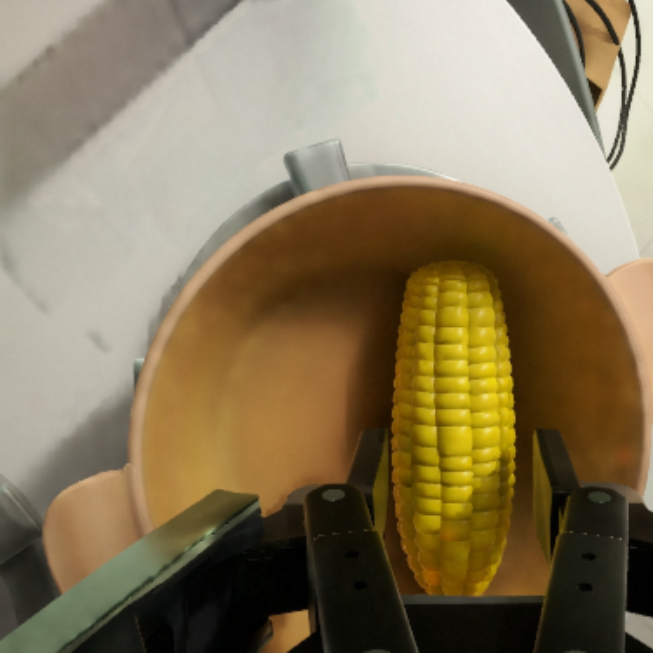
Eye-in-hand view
Query: Say whether the arm needs to shift left or right to align with point (378, 352).
[a] left
[b] right
Result: [a]
Query: How far apart are the fingertips and point (498, 80)?
[a] 28.3 cm
[b] 128.0 cm
[c] 60.2 cm
[d] 13.3 cm
Result: [d]
Query: would 1 cm of forward travel leave the gripper short of point (378, 352)
[a] Yes
[b] No
Result: [a]
Query: What three-part shift, in the hand's frame, reaches point (561, 317)?
[a] left: 2.7 cm, up: 3.4 cm, forward: 1.9 cm
[b] left: 2.7 cm, down: 3.4 cm, forward: 1.9 cm
[c] right: 2.7 cm, down: 3.4 cm, forward: 1.9 cm
[d] right: 2.7 cm, up: 3.4 cm, forward: 1.9 cm
Result: [d]
